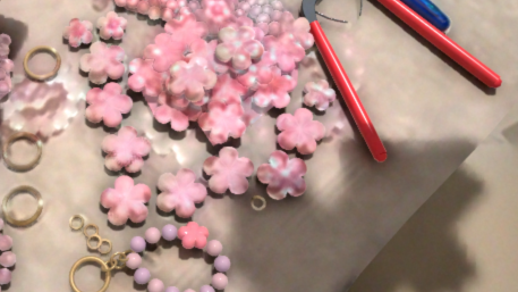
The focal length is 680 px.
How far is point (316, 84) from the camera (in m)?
0.394
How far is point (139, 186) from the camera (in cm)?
37.2
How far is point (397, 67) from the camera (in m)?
0.405
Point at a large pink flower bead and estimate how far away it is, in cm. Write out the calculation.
Position in the image: (234, 43)
Opposite edges: (225, 27), (248, 66)
Span in the image = √((248 - 225)² + (66 - 27)²) = 45 px
Real span ≈ 2.7 cm
Distance = focal length · real span / span in the image = 680 · 2.7 / 45 = 40.8 cm
